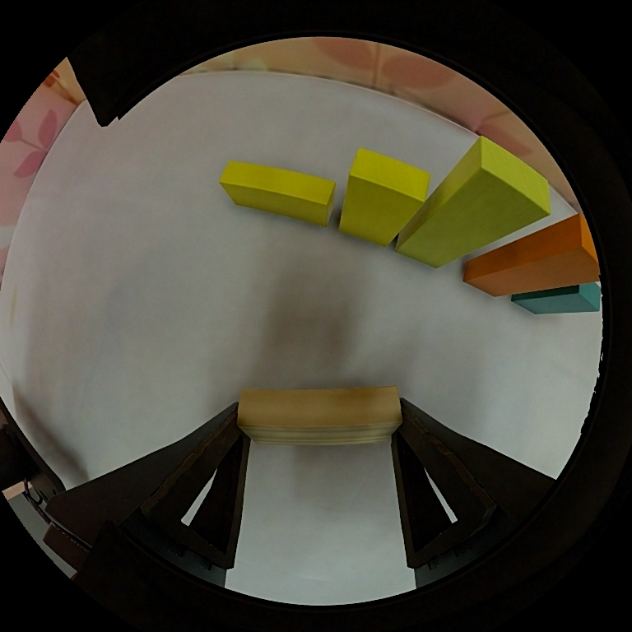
Euclidean distance the long yellow block near (434,239) to the short yellow block near (372,204) (cm): 3.3
the striped wooden block near (328,423) to the spot at (386,429) dist (cm): 2.3
distance from camera to the spot at (214,113) (cm): 14.1
the orange block near (539,254) distance from the spot at (214,113) (cm): 23.3
distance to the spot at (209,167) minus distance to the striped wooden block near (328,423) (cm): 6.0
